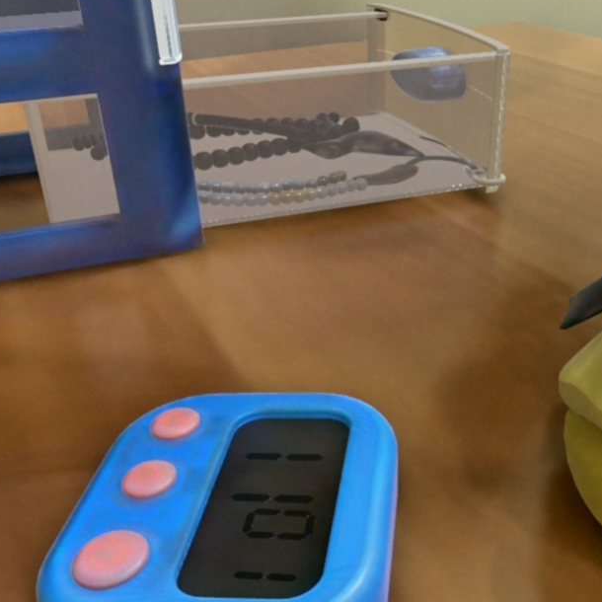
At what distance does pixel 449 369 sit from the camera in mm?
207

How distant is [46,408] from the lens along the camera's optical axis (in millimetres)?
204

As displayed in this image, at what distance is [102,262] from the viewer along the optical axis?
0.278m

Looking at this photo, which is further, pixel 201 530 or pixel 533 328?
pixel 533 328

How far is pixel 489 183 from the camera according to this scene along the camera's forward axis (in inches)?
12.08

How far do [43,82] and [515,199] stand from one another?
0.178 metres

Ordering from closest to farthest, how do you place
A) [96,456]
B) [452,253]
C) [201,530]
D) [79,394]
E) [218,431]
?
[201,530] → [218,431] → [96,456] → [79,394] → [452,253]

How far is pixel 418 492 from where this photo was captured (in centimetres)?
16.5

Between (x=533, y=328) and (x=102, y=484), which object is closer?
(x=102, y=484)

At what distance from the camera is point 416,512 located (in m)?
0.160

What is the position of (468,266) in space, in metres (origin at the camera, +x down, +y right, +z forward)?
(-0.011, 0.057, 0.261)

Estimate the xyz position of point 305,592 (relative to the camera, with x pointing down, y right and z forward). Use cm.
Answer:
(4.8, 0.1, 12.5)

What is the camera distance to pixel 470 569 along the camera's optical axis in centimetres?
14.5

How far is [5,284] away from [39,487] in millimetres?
112

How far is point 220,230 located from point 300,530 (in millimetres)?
179

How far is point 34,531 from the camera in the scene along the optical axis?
0.538 feet

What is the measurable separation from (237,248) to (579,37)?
17.36 inches
